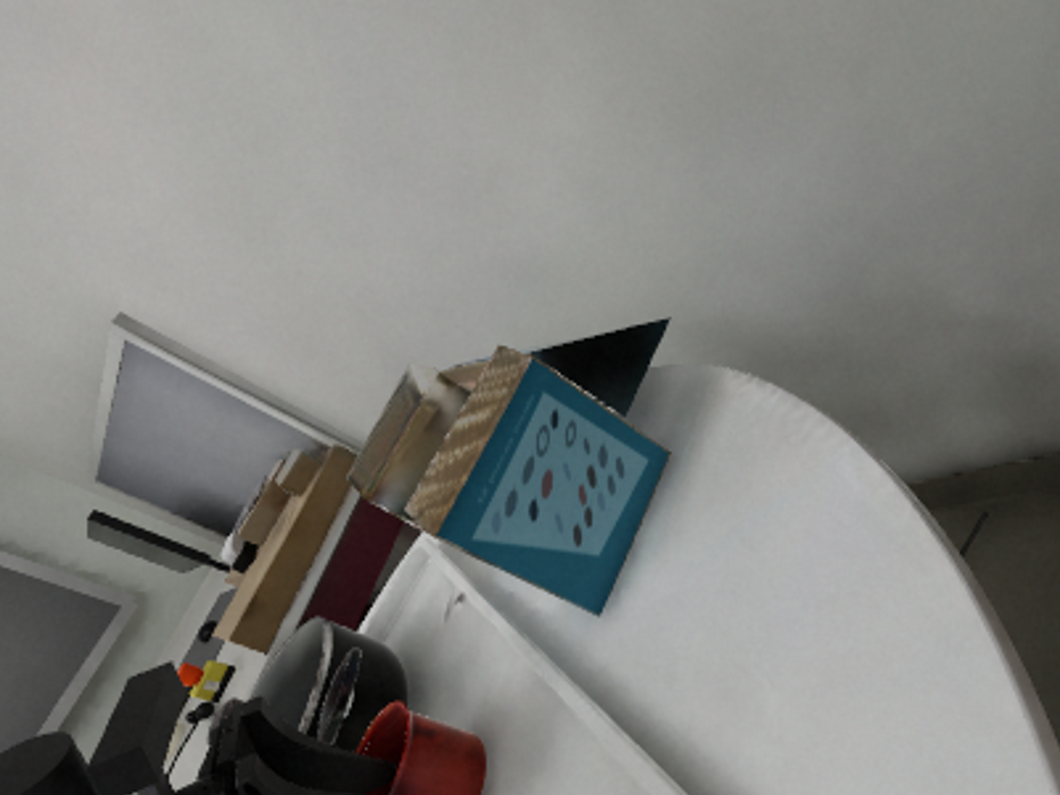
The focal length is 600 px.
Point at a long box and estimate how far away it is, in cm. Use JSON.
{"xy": [315, 516], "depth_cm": 137.8}
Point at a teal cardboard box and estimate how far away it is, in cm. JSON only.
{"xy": [463, 429], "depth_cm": 43.3}
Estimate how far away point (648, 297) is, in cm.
84.9
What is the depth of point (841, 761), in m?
0.30
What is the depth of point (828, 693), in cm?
32.3
